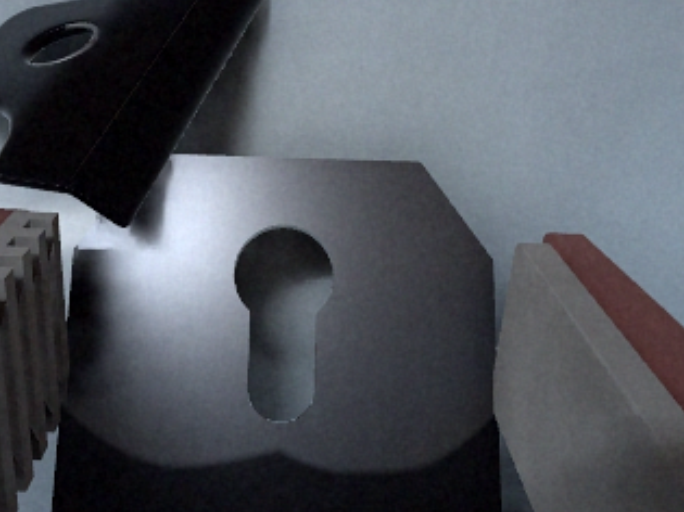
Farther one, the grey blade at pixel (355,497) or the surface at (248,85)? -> surface at (248,85)
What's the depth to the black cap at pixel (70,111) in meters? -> 0.08
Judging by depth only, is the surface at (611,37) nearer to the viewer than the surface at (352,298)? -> nope
